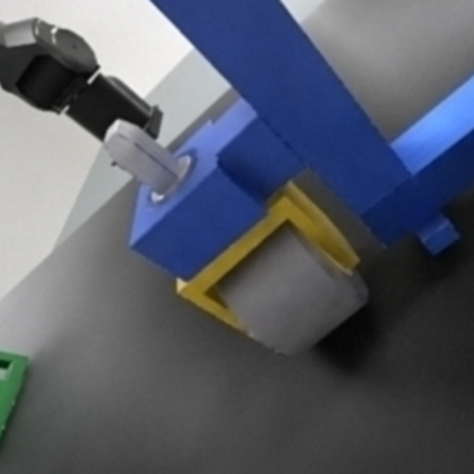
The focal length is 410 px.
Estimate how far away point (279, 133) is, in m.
0.082
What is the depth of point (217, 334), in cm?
15.4
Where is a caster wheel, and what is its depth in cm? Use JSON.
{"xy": [303, 287], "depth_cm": 9.4}
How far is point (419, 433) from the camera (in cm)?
8.7
